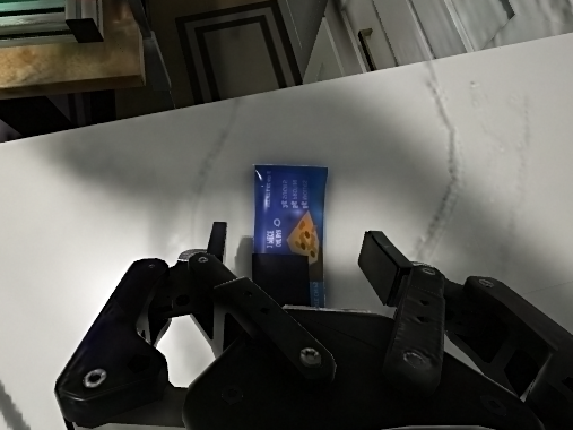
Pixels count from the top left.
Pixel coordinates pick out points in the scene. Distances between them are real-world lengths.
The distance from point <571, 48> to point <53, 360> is 43.8 centimeters.
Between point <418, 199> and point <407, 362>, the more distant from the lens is point <418, 199>.
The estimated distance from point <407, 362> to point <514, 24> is 52.9 centimeters.
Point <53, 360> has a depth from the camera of 15.7 centimeters.
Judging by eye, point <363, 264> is 16.7 centimeters from the camera.
